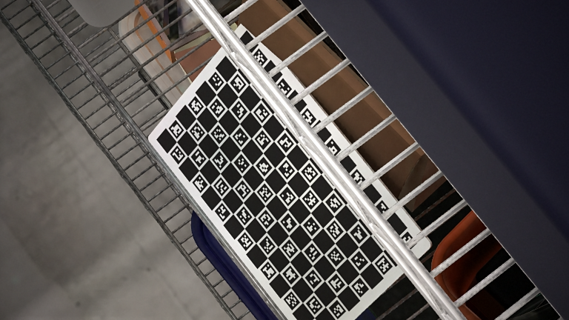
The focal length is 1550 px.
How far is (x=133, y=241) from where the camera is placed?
238.8 centimetres

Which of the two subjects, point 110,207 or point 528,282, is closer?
point 528,282

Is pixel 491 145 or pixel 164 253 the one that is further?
pixel 164 253

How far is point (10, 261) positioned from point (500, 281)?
1080mm

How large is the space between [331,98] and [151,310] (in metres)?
0.918

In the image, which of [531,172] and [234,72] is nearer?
[531,172]

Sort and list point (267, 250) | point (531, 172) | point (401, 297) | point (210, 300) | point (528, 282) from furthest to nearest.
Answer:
point (210, 300) > point (401, 297) > point (267, 250) > point (528, 282) > point (531, 172)

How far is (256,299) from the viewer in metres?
2.027

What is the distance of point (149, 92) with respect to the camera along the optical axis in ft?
8.038

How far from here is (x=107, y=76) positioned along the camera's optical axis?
96.77 inches

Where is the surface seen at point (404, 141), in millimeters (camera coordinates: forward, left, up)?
(1475, -114, 17)

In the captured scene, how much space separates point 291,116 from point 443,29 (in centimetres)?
14.6

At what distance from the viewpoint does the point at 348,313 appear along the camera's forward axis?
5.183 ft

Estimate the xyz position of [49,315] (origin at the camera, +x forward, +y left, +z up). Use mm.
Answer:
(2360, 359, -238)

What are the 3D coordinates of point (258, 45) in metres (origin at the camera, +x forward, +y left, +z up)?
(1.567, 0.026, 0.116)

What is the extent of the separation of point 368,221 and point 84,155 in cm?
162.3

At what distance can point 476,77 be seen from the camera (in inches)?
27.63

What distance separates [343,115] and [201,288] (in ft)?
2.923

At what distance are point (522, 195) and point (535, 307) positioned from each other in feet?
2.266

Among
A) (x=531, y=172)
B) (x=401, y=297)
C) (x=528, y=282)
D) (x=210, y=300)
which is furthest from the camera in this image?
(x=210, y=300)

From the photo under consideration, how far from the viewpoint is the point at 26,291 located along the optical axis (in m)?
2.370

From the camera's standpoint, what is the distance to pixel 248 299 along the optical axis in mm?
2019

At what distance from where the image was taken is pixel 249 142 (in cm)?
160.2
